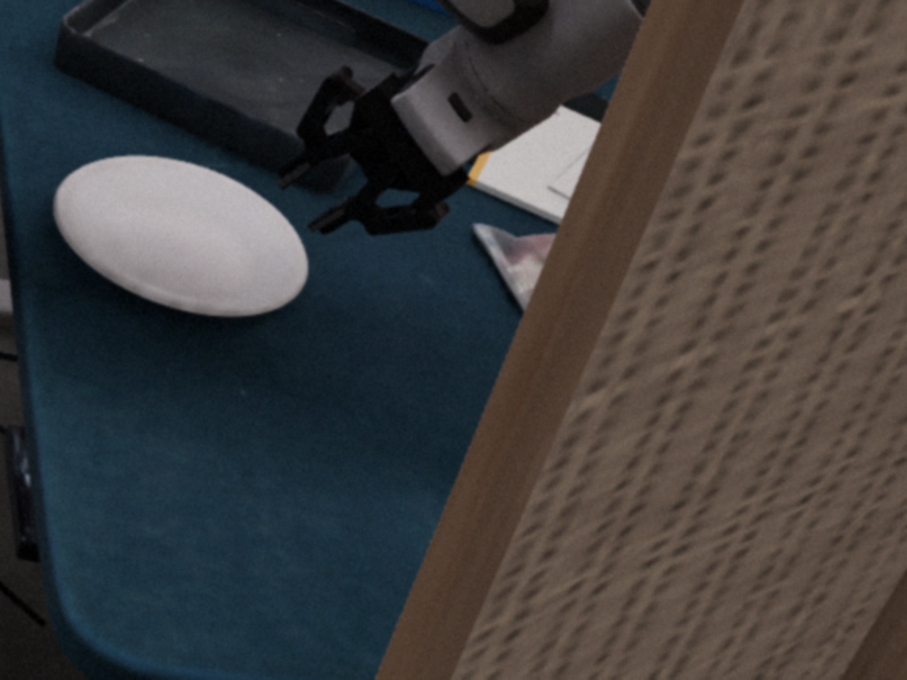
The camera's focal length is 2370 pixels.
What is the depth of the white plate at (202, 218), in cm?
184.9
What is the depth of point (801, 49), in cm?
91.5
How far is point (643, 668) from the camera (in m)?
1.19
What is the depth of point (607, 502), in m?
1.03
